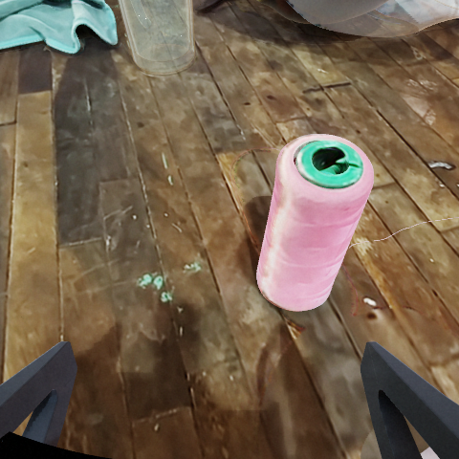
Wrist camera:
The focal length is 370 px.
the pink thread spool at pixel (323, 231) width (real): 4.4 cm
